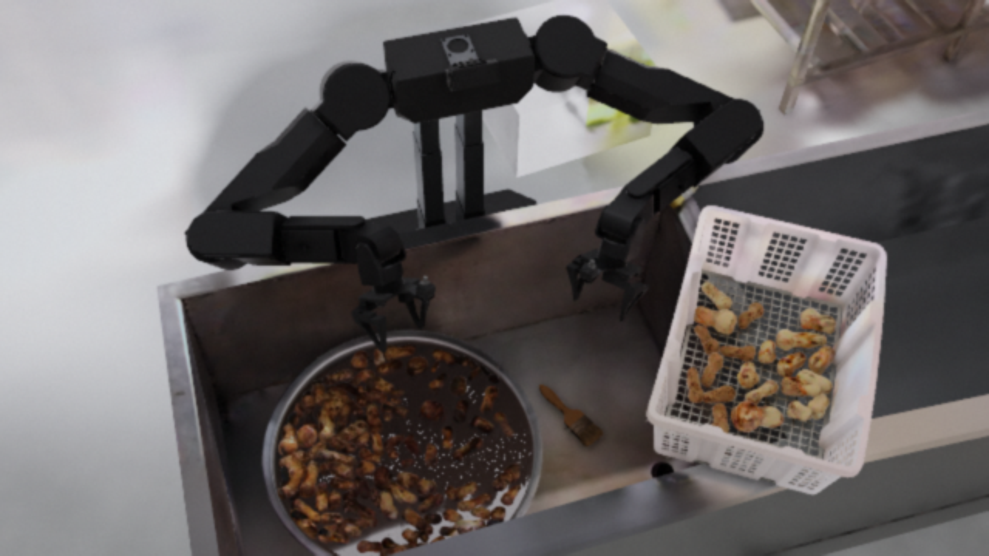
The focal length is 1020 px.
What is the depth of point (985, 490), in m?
2.19
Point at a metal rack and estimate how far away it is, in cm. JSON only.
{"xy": [805, 59], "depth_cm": 323.1}
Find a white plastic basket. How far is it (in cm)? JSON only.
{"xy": [821, 255], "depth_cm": 186.4}
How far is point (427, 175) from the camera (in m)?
2.23
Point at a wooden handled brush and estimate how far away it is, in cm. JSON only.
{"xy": [575, 425], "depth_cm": 221.9}
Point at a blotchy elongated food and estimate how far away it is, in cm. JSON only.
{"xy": [801, 388], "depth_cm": 180.0}
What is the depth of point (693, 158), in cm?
190.9
